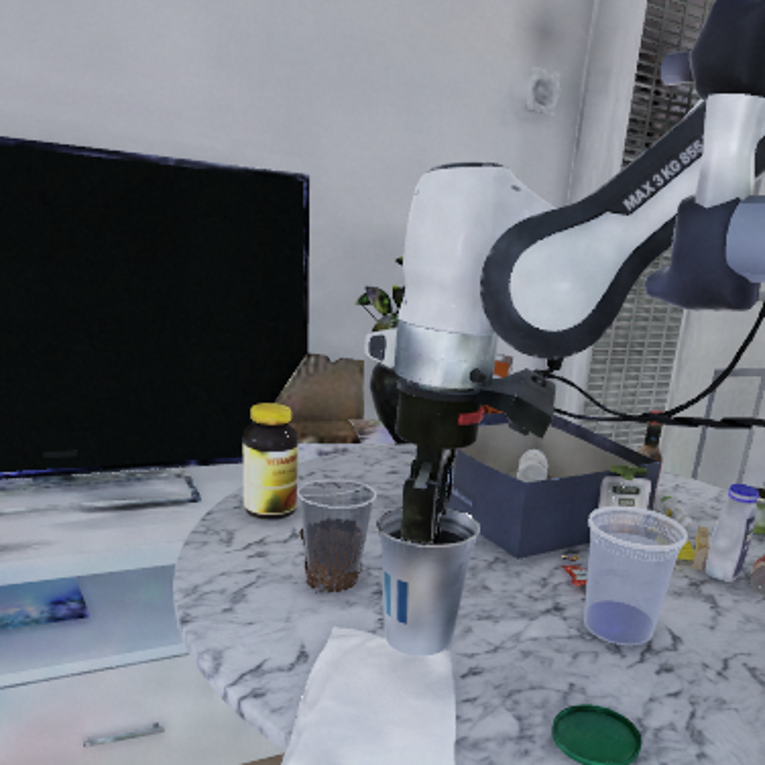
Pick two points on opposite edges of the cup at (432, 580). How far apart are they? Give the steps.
Physical size ~ 7.7 cm
Edge pixels: (383, 580), (465, 580)
Apparent size = 465 - 383 = 82 px
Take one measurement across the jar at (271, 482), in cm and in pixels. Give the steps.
Physical size ~ 14.2 cm
Edge pixels: (271, 425), (271, 520)
Apparent size = 520 - 425 = 95 px
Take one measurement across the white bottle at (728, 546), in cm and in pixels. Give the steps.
Physical size ~ 11.7 cm
Edge pixels: (721, 579), (740, 502)
Apparent size = sqrt((740 - 721)**2 + (579 - 502)**2) = 79 px
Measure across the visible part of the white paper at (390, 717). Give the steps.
Physical size ~ 15.2 cm
Edge pixels: (299, 705), (455, 727)
Apparent size = sqrt((455 - 299)**2 + (727 - 705)**2) = 158 px
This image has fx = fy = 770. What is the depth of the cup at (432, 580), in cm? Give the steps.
Depth = focal length * physical size / apparent size = 770 * 7.7 / 82 = 72.3 cm
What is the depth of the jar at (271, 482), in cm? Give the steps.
Depth = focal length * physical size / apparent size = 770 * 14.2 / 95 = 115.1 cm
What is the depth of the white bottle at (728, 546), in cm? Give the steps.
Depth = focal length * physical size / apparent size = 770 * 11.7 / 79 = 114.0 cm
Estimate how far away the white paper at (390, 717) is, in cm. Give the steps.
Depth = focal length * physical size / apparent size = 770 * 15.2 / 158 = 74.1 cm
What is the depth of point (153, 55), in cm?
150.4
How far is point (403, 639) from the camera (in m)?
0.726
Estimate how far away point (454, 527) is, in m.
0.765
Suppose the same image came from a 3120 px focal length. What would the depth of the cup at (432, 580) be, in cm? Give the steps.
Depth = focal length * physical size / apparent size = 3120 * 7.7 / 82 = 293.0 cm
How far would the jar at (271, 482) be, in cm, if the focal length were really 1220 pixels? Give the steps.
Depth = focal length * physical size / apparent size = 1220 * 14.2 / 95 = 182.4 cm
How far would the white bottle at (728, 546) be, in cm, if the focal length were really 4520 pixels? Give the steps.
Depth = focal length * physical size / apparent size = 4520 * 11.7 / 79 = 669.4 cm
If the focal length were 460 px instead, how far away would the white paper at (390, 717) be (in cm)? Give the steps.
Depth = focal length * physical size / apparent size = 460 * 15.2 / 158 = 44.3 cm
